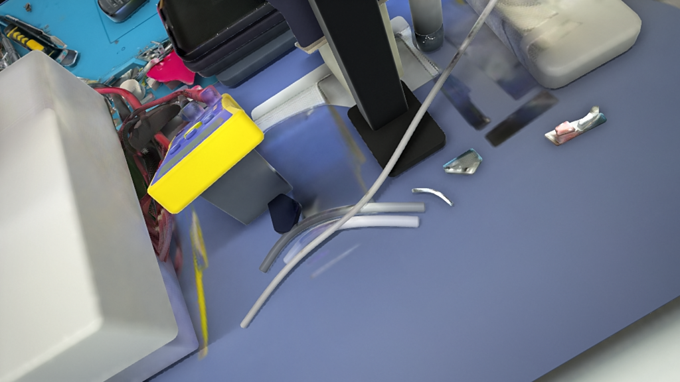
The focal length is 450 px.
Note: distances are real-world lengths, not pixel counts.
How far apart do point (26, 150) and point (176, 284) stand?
0.430 feet

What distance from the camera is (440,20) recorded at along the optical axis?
12.86 inches

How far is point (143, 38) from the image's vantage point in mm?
451

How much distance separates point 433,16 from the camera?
1.044 feet

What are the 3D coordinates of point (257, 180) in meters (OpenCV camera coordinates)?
(-0.055, -0.007, 0.307)

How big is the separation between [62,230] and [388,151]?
20.4 centimetres

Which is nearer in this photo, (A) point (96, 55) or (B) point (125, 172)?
(B) point (125, 172)

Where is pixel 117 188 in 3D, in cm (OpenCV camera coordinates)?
(-14.5, -0.2, 29.7)

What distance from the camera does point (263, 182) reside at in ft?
1.027

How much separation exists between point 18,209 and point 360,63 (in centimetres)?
21.0

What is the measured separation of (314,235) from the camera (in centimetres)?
31.5

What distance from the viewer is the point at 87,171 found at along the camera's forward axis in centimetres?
27.6

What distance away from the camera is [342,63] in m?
0.264

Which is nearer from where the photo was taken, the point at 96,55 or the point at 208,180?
the point at 208,180

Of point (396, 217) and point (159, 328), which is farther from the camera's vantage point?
point (396, 217)

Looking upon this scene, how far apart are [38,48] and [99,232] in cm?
33.0

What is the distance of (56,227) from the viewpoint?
0.242m
